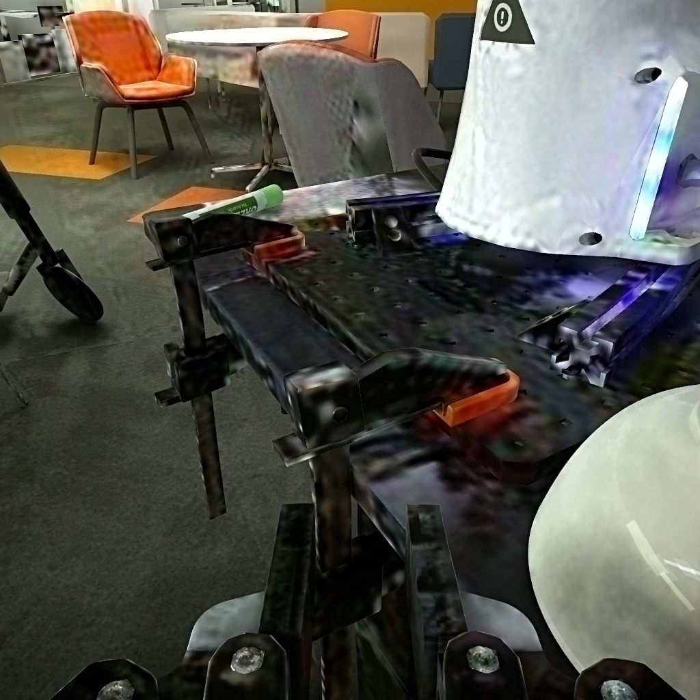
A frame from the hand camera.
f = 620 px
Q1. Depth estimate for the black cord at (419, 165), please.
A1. 58.6 cm

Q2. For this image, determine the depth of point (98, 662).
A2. 9.3 cm

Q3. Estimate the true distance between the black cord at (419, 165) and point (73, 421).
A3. 129.6 cm

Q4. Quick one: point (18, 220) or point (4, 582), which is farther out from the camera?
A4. Point (18, 220)

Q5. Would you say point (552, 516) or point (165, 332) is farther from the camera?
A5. Point (165, 332)

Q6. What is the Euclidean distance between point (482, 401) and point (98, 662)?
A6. 18.7 cm

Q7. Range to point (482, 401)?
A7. 25.3 cm

